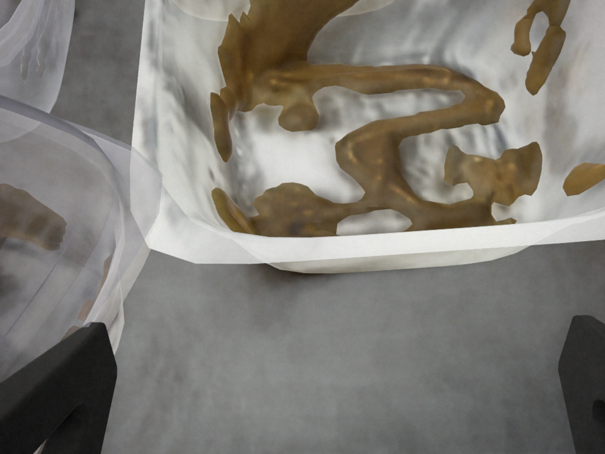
* **claw tip to point x=566, y=270 distance (millimetres):** 91
* **fingertips to point x=135, y=10 along approach axis (millimetres):** 151
* **point x=265, y=408 approach-axis distance ahead of gripper (millimetres):** 21
